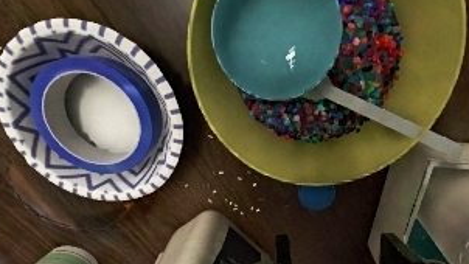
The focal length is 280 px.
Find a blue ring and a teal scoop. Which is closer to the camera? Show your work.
Blue ring: pixel (83, 156), depth: about 24.6 cm
Teal scoop: pixel (269, 30), depth: about 20.1 cm
Compare the depths: 20.1 < 24.6
Closer: teal scoop
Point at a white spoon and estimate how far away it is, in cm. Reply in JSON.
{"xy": [323, 87], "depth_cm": 21.3}
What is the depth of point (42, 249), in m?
0.33
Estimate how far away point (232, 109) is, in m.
0.22
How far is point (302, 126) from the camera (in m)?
0.24
